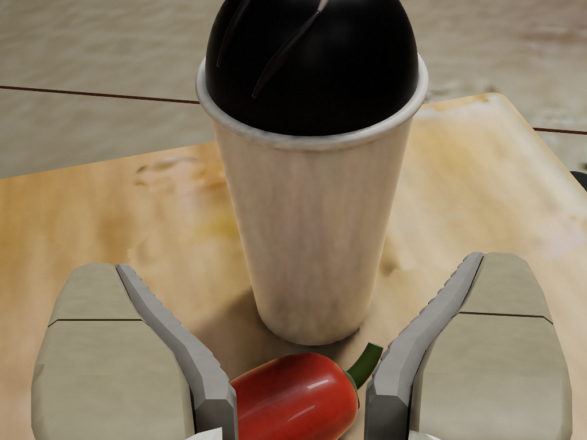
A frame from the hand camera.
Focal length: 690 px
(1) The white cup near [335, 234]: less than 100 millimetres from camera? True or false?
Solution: false
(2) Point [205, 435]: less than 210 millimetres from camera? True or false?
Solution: true
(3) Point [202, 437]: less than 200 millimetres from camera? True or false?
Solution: true
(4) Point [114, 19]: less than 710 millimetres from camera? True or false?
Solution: false
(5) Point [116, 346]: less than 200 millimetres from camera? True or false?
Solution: true
